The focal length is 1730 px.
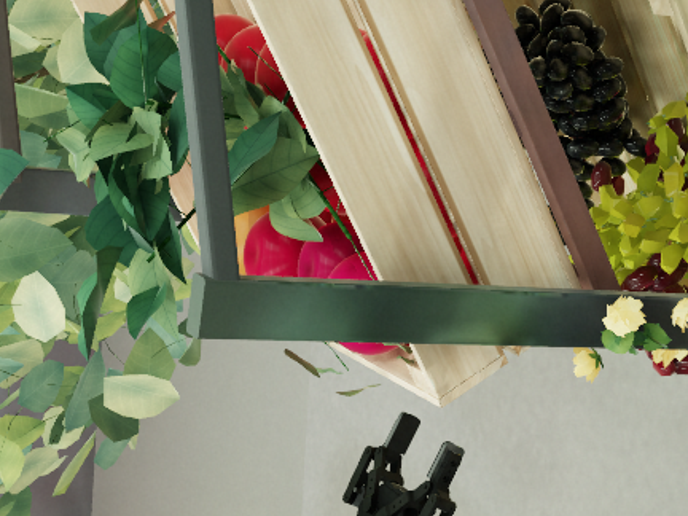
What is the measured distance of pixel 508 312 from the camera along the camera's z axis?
1.194 m

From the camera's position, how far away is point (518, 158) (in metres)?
1.222

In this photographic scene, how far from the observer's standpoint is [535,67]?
1524mm

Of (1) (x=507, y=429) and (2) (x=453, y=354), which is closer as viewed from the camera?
(2) (x=453, y=354)

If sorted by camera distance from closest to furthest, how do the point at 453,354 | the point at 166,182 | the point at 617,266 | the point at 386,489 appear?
the point at 453,354 → the point at 166,182 → the point at 617,266 → the point at 386,489

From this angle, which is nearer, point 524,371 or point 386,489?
point 386,489

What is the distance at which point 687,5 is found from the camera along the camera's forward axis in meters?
1.249

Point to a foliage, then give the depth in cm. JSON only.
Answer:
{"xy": [142, 53], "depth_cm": 127.3}

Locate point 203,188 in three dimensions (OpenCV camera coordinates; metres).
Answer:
(-0.088, -0.043, 1.077)

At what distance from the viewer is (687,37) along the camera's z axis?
1.255m

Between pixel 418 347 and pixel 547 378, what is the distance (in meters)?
2.110

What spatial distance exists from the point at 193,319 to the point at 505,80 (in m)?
0.277

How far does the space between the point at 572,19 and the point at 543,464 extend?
1857mm

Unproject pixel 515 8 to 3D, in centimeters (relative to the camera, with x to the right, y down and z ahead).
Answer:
(16.7, -24.4, 168.4)

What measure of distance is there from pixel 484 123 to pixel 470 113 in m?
0.014

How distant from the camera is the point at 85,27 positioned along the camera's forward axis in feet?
4.534

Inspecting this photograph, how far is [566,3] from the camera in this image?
1.579 metres

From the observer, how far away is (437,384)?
1228 millimetres
